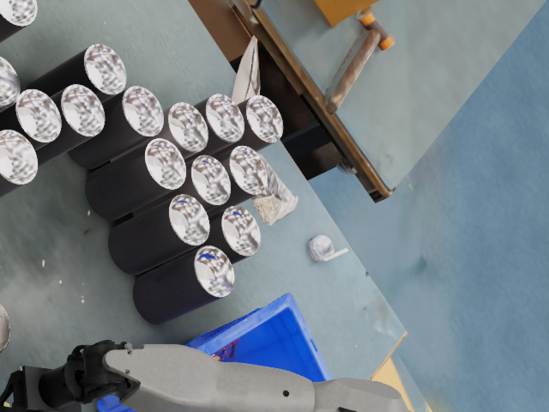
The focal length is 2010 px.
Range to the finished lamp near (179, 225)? 3.32 metres.
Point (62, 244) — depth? 3.29 metres.
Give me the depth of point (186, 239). 3.32 metres.
